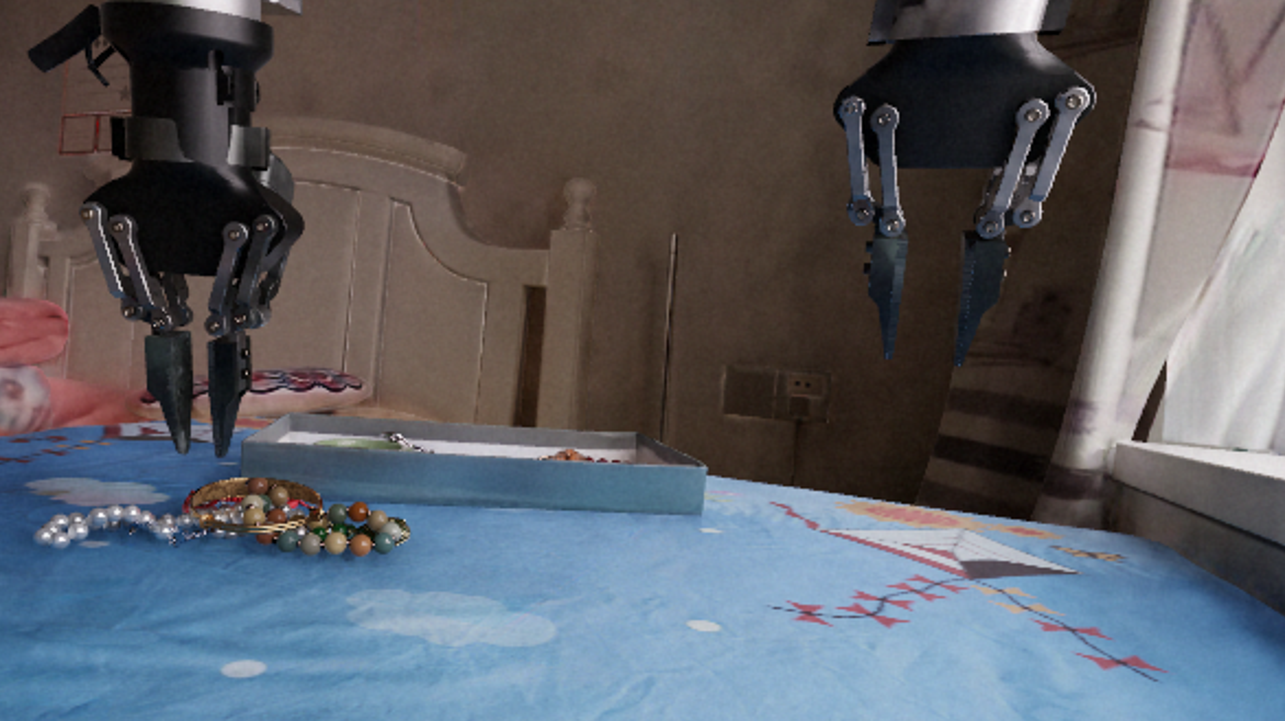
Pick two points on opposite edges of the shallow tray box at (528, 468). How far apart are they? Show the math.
Real size: about 29.7 cm
Endpoints: (241, 452), (705, 479)
Apparent size = sqrt((705 - 241)^2 + (479 - 452)^2) = 465 px
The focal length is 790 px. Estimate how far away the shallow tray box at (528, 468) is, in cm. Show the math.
Distance = focal length * real size / apparent size = 790 * 29.7 / 465 = 50.5 cm
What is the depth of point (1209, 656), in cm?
32.6
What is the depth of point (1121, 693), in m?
0.281
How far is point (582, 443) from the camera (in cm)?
69.2
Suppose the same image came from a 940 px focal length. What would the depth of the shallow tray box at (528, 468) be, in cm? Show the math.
Distance = focal length * real size / apparent size = 940 * 29.7 / 465 = 60.0 cm
